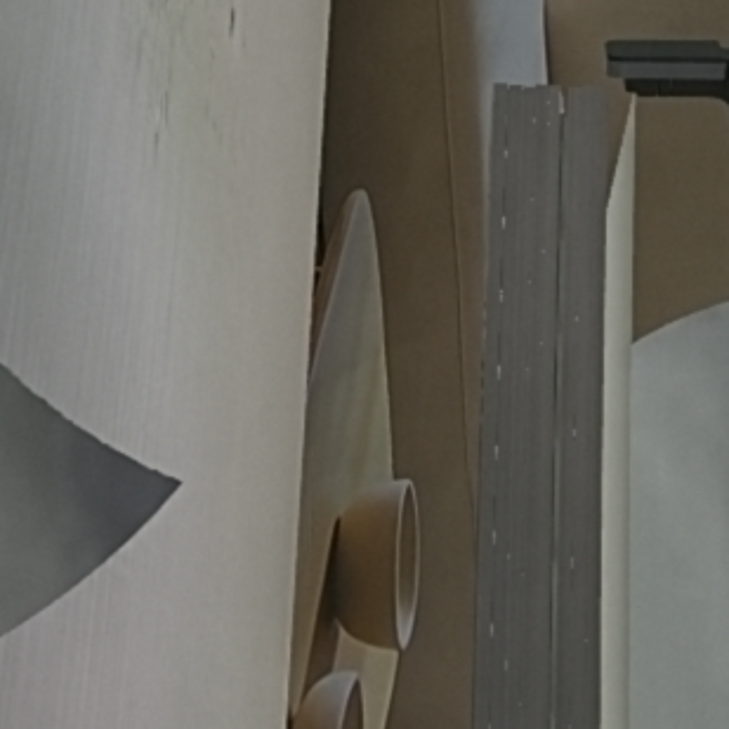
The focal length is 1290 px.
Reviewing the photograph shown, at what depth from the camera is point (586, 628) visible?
0.446 ft

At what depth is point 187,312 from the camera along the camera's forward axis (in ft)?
2.029

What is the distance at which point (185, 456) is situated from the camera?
610 mm

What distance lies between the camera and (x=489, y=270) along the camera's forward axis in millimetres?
151

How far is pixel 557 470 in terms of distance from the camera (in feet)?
0.470

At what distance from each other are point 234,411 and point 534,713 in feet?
1.906

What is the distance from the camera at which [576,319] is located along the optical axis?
0.484 feet

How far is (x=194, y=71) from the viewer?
2.095ft

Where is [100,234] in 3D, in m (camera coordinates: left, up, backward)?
(0.097, 0.047, -0.502)

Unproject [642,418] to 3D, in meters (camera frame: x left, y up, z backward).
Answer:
(-0.049, -0.010, -0.225)

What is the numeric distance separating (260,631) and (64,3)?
406 millimetres

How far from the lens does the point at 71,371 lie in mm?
469

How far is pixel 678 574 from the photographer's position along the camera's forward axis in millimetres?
202

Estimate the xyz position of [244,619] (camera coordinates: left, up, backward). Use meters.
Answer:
(0.067, -0.144, -0.722)
